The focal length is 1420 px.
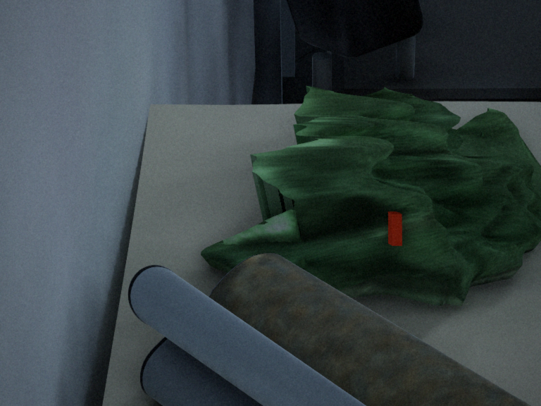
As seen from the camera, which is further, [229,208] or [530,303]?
[229,208]

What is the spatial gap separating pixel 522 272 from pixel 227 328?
12.09 inches

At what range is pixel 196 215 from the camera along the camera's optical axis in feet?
3.791

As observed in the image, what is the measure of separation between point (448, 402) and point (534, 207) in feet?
0.990

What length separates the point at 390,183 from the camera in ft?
3.602

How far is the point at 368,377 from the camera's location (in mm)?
876

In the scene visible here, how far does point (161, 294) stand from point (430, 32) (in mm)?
977

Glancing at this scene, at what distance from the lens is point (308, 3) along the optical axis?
5.098 ft

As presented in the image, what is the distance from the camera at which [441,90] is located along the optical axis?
1.648 meters

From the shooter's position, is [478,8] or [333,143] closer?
[333,143]

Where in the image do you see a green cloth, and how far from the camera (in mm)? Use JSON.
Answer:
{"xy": [444, 200], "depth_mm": 1085}

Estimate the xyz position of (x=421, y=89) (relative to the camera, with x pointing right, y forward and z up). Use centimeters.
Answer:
(17.5, 165.0, 13.1)

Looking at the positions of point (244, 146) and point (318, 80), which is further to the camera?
point (318, 80)

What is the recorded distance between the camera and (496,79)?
1.668m

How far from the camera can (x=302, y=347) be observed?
2.982ft

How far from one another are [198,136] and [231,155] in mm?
48

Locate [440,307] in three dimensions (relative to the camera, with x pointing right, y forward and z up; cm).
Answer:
(12.4, 103.5, -7.6)

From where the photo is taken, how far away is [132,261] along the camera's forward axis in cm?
109.7
